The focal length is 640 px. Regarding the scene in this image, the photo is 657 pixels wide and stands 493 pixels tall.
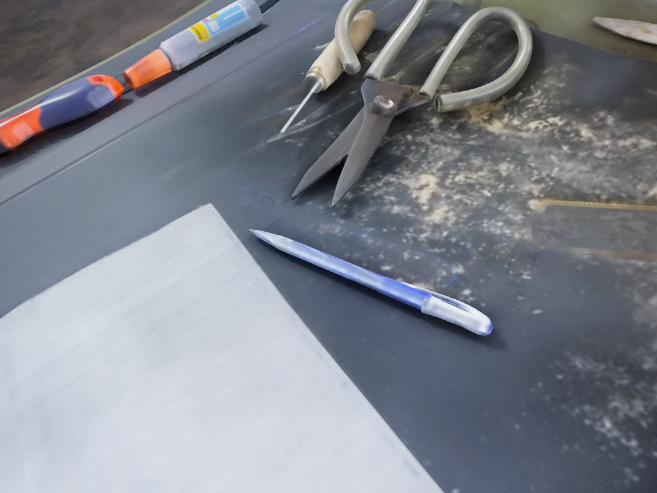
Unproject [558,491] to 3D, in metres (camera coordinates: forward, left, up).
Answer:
(0.242, -0.088, -0.093)

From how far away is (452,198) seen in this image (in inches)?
14.61

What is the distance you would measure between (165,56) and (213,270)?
241 mm

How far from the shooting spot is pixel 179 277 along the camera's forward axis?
342 millimetres

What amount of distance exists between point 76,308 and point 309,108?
0.666 feet

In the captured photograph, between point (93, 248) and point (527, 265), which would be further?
point (93, 248)

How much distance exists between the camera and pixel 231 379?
29.3cm

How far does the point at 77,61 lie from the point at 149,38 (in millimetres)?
1289

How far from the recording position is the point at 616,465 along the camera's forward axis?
0.247m

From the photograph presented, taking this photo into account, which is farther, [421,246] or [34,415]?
[421,246]

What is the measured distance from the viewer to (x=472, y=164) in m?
0.388

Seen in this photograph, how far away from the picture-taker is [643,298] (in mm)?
302

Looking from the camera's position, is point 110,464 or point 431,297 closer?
point 110,464

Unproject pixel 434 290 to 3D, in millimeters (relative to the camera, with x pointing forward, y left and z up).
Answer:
(324, -54, -22)

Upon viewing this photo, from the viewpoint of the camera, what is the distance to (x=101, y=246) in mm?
371

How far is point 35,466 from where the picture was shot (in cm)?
27.3

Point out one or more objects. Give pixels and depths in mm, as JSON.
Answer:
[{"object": "blue ballpoint pen", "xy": [384, 284], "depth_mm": 316}, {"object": "scissors", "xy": [375, 123], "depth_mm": 396}, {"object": "white plastic bottle", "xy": [242, 22], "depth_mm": 532}, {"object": "wood handled awl", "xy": [331, 63], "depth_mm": 439}]

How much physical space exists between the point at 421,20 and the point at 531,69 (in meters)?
0.102
